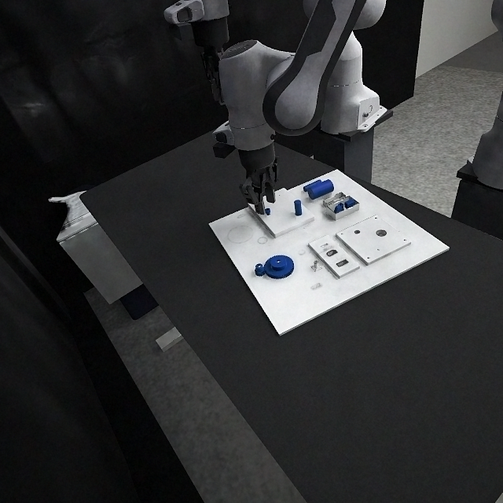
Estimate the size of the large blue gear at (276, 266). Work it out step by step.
Physical size: about 6.2 cm
Edge pixels: (264, 266), (293, 266)
Size in the image = 293 - 264 = 29 px
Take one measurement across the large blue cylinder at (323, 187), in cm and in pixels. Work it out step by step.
Physical size: about 6.6 cm
Edge pixels: (308, 194), (333, 184)
Size in the image = sqrt((333 - 308)^2 + (194 - 184)^2) = 27 px
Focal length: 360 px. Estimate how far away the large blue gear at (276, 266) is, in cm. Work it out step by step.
Depth = focal length * physical size / size in the image = 360 * 6.2 / 29 = 77.0 cm
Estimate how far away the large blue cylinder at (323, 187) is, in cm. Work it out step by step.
Depth = focal length * physical size / size in the image = 360 * 6.6 / 27 = 88.0 cm
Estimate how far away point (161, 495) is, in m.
1.173
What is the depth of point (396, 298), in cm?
66.2
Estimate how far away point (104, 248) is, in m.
1.457
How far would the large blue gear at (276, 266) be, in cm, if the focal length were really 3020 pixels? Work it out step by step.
Depth = focal length * physical size / size in the image = 3020 * 6.2 / 29 = 645.7 cm
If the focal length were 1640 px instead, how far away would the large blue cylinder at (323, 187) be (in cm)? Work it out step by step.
Depth = focal length * physical size / size in the image = 1640 * 6.6 / 27 = 400.9 cm
